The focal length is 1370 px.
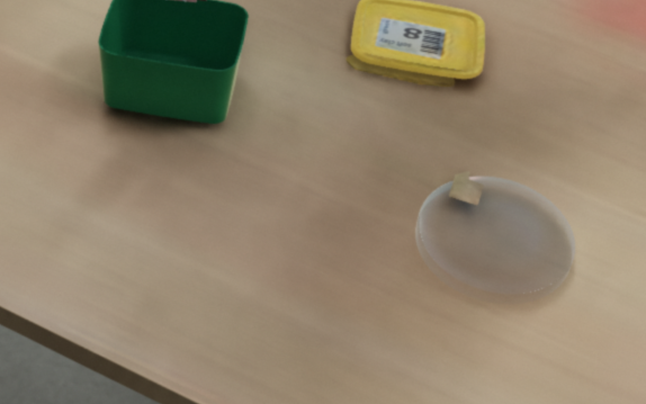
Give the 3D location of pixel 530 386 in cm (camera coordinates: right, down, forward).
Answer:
(11.6, 10.3, 76.4)

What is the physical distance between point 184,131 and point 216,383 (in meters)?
0.20

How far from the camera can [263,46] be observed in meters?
0.94

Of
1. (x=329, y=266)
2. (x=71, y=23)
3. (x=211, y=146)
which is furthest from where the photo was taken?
(x=71, y=23)

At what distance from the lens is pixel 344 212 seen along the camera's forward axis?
2.752 ft

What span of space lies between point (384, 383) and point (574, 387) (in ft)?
0.35

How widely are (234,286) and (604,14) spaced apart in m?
0.39

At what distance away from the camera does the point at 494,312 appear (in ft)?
2.62

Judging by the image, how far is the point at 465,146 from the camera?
892 millimetres

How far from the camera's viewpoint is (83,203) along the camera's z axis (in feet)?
2.69

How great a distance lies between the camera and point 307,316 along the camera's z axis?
779mm

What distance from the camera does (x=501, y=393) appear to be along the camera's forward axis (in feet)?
2.49

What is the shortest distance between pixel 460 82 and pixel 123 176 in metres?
0.25

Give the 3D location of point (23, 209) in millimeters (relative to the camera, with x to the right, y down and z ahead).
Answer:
(-177, 5, 809)

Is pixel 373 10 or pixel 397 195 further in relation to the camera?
pixel 373 10

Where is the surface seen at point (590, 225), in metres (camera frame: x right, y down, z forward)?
(0.167, 0.015, 0.856)

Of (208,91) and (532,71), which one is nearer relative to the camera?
(208,91)

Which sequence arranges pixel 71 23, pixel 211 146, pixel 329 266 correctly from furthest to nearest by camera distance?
pixel 71 23
pixel 211 146
pixel 329 266

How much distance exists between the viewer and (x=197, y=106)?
86.2 cm

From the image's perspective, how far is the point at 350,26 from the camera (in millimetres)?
962

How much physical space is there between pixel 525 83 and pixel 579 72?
0.144 feet

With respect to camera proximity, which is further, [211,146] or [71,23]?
[71,23]

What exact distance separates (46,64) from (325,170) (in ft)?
0.65
